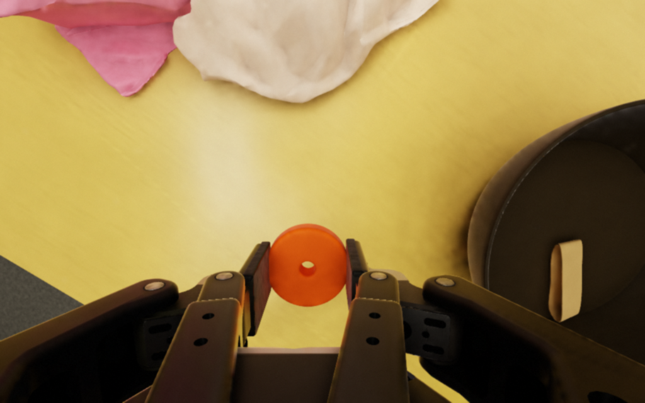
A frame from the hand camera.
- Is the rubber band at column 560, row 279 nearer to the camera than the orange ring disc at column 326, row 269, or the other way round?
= orange ring disc
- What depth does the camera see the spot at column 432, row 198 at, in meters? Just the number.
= 0.228
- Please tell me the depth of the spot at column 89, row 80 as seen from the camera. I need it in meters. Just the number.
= 0.211
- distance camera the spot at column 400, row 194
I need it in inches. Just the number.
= 8.9
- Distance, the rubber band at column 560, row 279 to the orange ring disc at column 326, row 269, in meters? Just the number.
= 0.193
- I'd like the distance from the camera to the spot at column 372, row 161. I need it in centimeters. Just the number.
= 22.3
